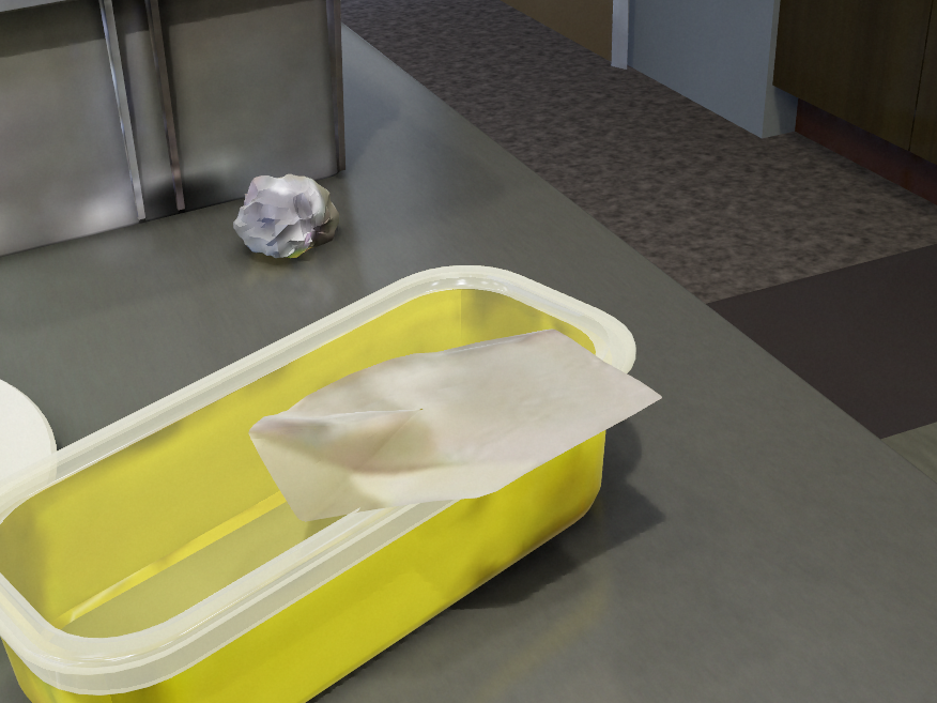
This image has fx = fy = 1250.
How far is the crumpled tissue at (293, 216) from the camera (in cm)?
70.5
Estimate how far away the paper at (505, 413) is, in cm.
40.8
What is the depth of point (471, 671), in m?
0.411
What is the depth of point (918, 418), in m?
2.087
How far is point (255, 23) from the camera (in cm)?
69.5
